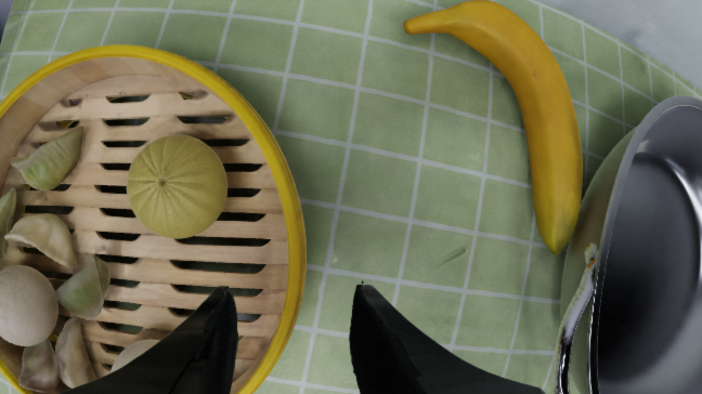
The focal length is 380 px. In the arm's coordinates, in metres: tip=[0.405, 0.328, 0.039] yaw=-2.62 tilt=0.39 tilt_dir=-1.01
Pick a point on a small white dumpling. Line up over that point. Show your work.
Small white dumpling: at (41, 236)
Going straight down, the gripper lands at: (298, 280)
Gap right in the picture ≈ -0.150 m
Gap up in the picture ≈ 0.016 m
Picture right, in the arm's axes = (cos(yaw), sin(yaw)) = (cos(-2.62), sin(-2.62)) = (-0.867, -0.498)
Picture up, in the arm's axes = (-sin(yaw), cos(yaw)) = (0.498, -0.867)
Move = gap right × picture right + gap up × picture up = -0.150 × (-0.867, -0.498) + 0.016 × (0.498, -0.867) = (0.138, 0.061) m
New position = tip + move = (0.405, 0.328) + (0.138, 0.061) = (0.543, 0.389) m
Distance to move = √(0.138² + 0.061²) = 0.151 m
Already lined up (within 0.02 m)? 0.151 ≥ 0.02, so no
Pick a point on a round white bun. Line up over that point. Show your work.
Round white bun: at (16, 288)
Going straight down, the gripper lands at: (298, 280)
Gap right in the picture ≈ -0.160 m
Gap up in the picture ≈ -0.014 m
Picture right, in the arm's axes = (cos(yaw), sin(yaw)) = (cos(-2.62), sin(-2.62)) = (-0.867, -0.498)
Picture up, in the arm's axes = (-sin(yaw), cos(yaw)) = (0.498, -0.867)
Move = gap right × picture right + gap up × picture up = -0.160 × (-0.867, -0.498) + (-0.014) × (0.498, -0.867) = (0.132, 0.092) m
New position = tip + move = (0.405, 0.328) + (0.132, 0.092) = (0.537, 0.420) m
Distance to move = √(0.132² + 0.092²) = 0.161 m
Already lined up (within 0.02 m)? 0.161 ≥ 0.02, so no
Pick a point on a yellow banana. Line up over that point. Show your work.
Yellow banana: at (555, 183)
Going straight down, the gripper lands at: (298, 280)
Gap right in the picture ≈ 0.161 m
Gap up in the picture ≈ 0.050 m
Picture right, in the arm's axes = (cos(yaw), sin(yaw)) = (cos(-2.62), sin(-2.62)) = (-0.867, -0.498)
Picture up, in the arm's axes = (-sin(yaw), cos(yaw)) = (0.498, -0.867)
Move = gap right × picture right + gap up × picture up = 0.161 × (-0.867, -0.498) + 0.050 × (0.498, -0.867) = (-0.115, -0.124) m
New position = tip + move = (0.405, 0.328) + (-0.115, -0.124) = (0.290, 0.204) m
Distance to move = √((-0.115)² + (-0.124)²) = 0.169 m
Already lined up (within 0.02 m)? 0.169 ≥ 0.02, so no
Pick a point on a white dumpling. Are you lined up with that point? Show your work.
White dumpling: at (72, 349)
Going straight down, the gripper lands at: (298, 280)
Gap right in the picture ≈ -0.136 m
Gap up in the picture ≈ -0.052 m
Picture right, in the arm's axes = (cos(yaw), sin(yaw)) = (cos(-2.62), sin(-2.62)) = (-0.867, -0.498)
Picture up, in the arm's axes = (-sin(yaw), cos(yaw)) = (0.498, -0.867)
Move = gap right × picture right + gap up × picture up = -0.136 × (-0.867, -0.498) + (-0.052) × (0.498, -0.867) = (0.092, 0.113) m
New position = tip + move = (0.405, 0.328) + (0.092, 0.113) = (0.497, 0.441) m
Distance to move = √(0.092² + 0.113²) = 0.146 m
Lined up (within 0.02 m)? 0.146 ≥ 0.02, so no
